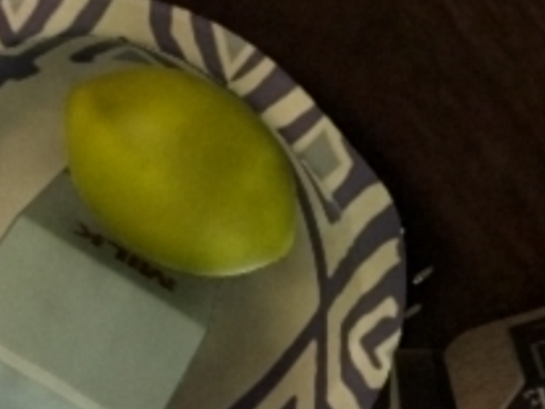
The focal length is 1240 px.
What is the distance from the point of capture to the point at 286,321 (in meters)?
0.34

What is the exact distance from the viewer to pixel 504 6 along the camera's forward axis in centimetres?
32.2

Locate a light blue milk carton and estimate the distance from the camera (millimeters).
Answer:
(53, 334), 278 millimeters

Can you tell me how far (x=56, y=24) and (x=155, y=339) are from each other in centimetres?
7.7

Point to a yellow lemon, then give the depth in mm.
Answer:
(145, 174), 281 mm

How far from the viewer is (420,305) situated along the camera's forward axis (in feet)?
1.13

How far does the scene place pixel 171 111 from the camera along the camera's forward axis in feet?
0.92

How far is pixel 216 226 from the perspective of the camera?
0.28m

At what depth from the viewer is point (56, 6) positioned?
29.6 cm

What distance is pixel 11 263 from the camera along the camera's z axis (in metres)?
0.28

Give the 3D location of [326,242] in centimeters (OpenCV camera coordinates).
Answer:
(1.4, 1.0, 32.6)

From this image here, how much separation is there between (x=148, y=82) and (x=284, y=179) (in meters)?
0.04

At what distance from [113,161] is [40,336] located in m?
0.04

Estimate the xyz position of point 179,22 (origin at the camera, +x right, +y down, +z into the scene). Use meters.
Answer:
(-0.021, -0.042, 0.294)

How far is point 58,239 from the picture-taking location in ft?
0.94
